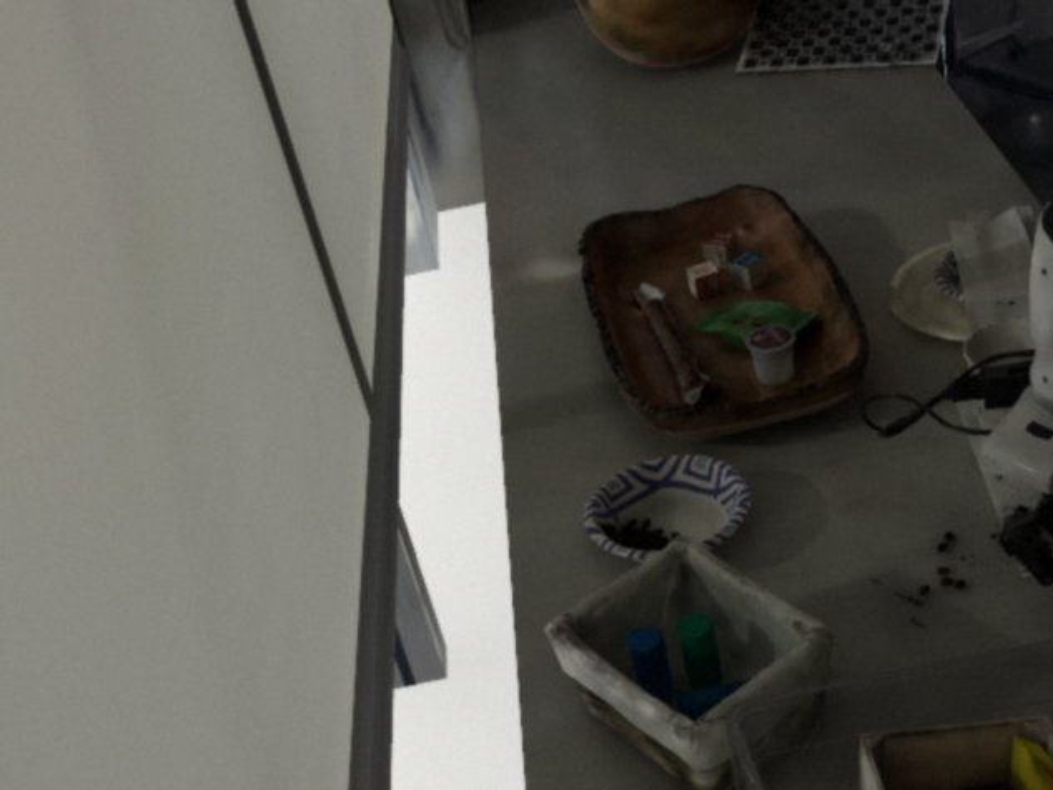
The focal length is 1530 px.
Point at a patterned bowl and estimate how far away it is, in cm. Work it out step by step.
Pixel: (644, 488)
Opposite edges: (583, 522), (750, 493)
Size in the image = √((750 - 583)² + (522 - 493)²) = 169 px
Real size ≈ 15.1 cm
Distance from the camera = focal length · real size / size in the image = 1530 · 15.1 / 169 = 136.7 cm
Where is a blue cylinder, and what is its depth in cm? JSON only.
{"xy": [651, 662], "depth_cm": 117.9}
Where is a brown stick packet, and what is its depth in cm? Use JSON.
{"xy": [672, 333], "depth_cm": 161.1}
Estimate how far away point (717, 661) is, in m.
1.199
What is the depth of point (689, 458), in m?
1.420
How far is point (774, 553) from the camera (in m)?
1.349
